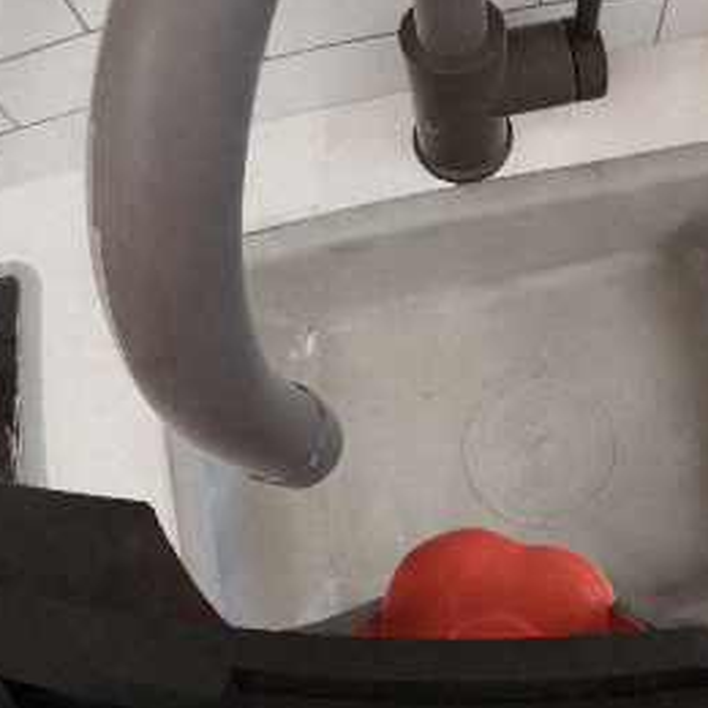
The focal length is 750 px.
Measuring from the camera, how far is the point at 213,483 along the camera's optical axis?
0.253 metres

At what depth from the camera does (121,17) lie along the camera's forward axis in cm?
7.5

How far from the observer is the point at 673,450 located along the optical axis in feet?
0.932

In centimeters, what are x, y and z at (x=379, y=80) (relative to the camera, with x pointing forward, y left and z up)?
(26.5, -0.8, 10.0)

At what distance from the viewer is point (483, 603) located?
5.20 inches

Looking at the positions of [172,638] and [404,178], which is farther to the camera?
[404,178]

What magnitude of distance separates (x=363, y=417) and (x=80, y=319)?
0.119 meters

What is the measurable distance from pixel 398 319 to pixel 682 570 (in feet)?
0.512

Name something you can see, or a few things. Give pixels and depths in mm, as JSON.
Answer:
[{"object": "tap lever", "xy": [586, 39], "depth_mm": 207}]

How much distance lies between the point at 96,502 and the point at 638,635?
3.8 centimetres

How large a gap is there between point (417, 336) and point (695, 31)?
170 millimetres

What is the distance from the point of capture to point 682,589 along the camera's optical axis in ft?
0.888

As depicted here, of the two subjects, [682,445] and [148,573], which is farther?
[682,445]

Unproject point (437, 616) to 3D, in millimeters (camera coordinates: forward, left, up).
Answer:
(133, -14, -49)

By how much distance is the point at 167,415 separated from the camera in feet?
0.361

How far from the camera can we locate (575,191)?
0.811ft

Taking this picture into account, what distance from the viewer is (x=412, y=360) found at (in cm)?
31.4
